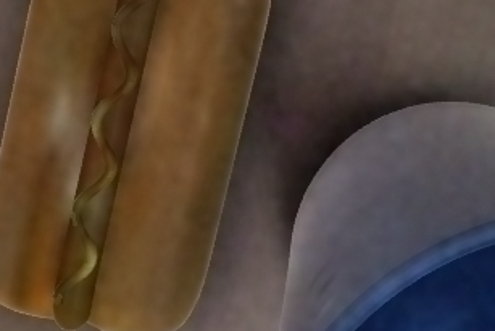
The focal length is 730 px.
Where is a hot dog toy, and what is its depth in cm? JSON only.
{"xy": [165, 10], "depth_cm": 15.2}
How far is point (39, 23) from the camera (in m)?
0.154
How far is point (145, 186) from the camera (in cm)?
15.6
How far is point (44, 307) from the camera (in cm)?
16.1
